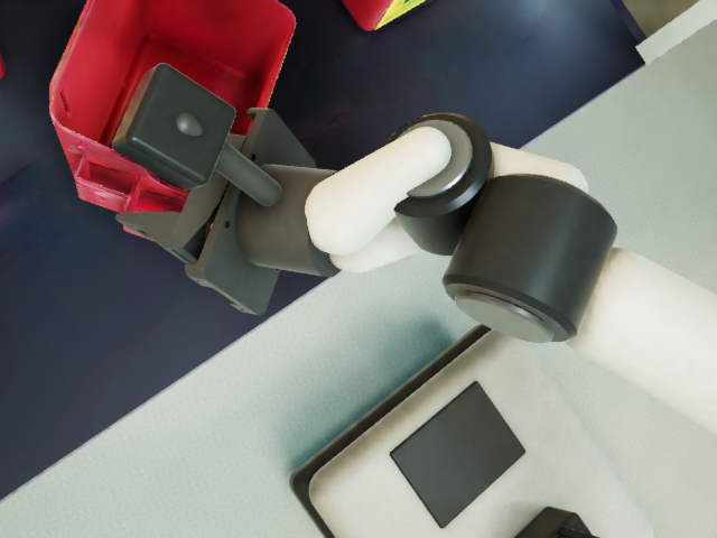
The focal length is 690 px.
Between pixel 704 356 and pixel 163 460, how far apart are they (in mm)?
1060

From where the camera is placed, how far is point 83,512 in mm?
1144

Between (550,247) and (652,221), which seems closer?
(550,247)

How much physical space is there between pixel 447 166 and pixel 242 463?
103.0cm

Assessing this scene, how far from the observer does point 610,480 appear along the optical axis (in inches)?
48.21

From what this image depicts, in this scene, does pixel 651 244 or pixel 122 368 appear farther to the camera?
pixel 651 244

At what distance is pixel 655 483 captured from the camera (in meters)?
1.490

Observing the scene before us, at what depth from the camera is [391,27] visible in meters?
0.636

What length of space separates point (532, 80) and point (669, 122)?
1.181 m

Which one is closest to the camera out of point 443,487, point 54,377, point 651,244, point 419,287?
point 54,377

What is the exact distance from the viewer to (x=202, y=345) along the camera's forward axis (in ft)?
1.744

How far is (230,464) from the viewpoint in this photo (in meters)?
1.230

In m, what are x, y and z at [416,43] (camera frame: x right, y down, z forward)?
(0.053, -0.209, 0.641)

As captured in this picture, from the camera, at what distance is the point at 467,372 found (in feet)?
3.888

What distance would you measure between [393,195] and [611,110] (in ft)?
4.846

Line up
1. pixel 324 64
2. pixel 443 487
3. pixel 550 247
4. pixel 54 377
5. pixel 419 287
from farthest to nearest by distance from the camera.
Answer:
1. pixel 419 287
2. pixel 443 487
3. pixel 324 64
4. pixel 54 377
5. pixel 550 247

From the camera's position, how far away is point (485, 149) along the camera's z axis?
0.322 m

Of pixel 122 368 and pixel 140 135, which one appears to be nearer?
pixel 140 135

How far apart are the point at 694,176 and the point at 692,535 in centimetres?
81.7

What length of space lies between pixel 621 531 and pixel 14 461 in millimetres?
1063

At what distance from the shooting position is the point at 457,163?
0.319 meters

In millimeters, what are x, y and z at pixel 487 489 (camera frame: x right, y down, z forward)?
(215, 366, 1151)

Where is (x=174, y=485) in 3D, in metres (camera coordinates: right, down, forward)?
(-0.322, 0.378, 1.195)
